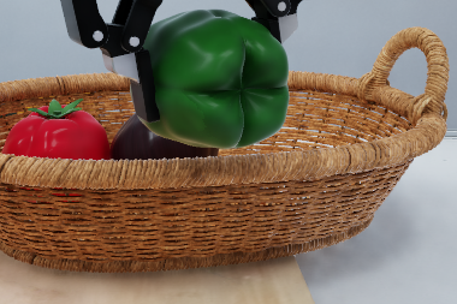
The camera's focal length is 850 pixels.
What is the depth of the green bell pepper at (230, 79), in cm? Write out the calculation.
Actual span ≈ 6.8 cm
Edges: (152, 74), (287, 83)
Span in the image = sqrt((287 - 152)^2 + (83 - 74)^2) = 135 px
Distance from the camera = focal length * actual span / span in the image = 850 * 6.8 / 135 = 42.8 cm
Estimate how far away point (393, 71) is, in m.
1.122
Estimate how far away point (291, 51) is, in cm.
114.3
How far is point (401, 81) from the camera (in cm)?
112.2
